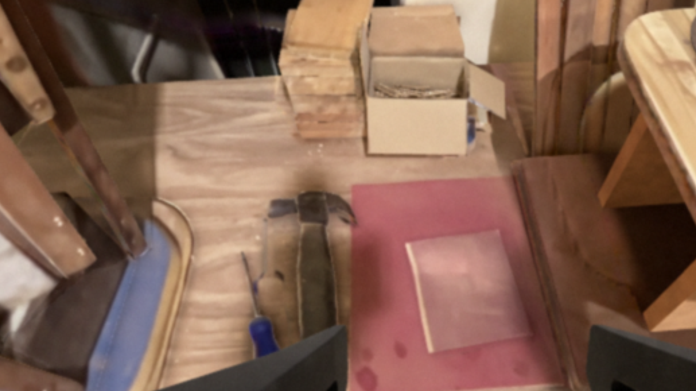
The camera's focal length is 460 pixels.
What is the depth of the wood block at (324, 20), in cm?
62.4
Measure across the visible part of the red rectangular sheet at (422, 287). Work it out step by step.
Actual size ≈ 21.9 cm
Endpoints: (350, 292), (538, 279)
Size in the image = sqrt((538 - 350)^2 + (292 - 279)^2) = 188 px
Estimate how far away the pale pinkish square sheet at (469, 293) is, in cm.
55.9
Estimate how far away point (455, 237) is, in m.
0.570
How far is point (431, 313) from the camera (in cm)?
51.6
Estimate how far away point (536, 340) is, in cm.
49.9
